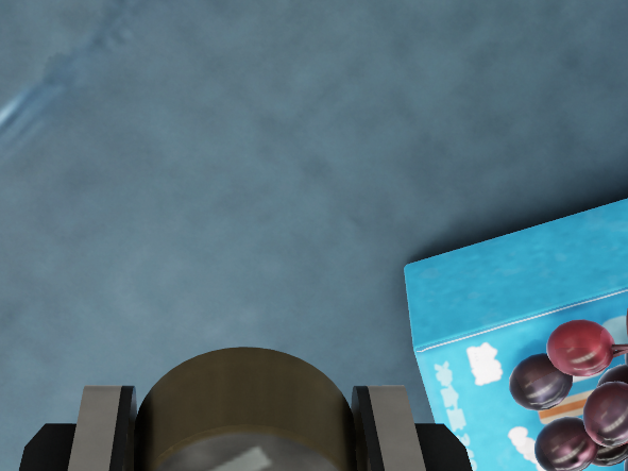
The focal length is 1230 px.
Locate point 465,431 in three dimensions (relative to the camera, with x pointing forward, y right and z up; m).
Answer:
(0.396, 0.048, -0.062)

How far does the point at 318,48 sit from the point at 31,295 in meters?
0.131

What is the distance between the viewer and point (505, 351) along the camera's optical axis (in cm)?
38.3

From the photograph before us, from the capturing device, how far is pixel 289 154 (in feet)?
1.319

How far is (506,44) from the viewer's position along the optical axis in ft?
1.281

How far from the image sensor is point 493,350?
0.383m

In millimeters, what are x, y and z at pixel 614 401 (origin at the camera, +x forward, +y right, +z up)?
(359, 86, -47)

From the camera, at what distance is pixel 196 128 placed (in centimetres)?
39.5

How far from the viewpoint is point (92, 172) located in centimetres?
39.9

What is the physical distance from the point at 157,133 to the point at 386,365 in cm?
12.0

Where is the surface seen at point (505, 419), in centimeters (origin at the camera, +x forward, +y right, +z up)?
(39.5, 6.0, -5.8)

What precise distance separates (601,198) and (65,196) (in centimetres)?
17.9

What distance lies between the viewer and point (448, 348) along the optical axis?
38.1 centimetres

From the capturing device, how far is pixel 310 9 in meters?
0.380

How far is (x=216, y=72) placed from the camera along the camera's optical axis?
387 mm
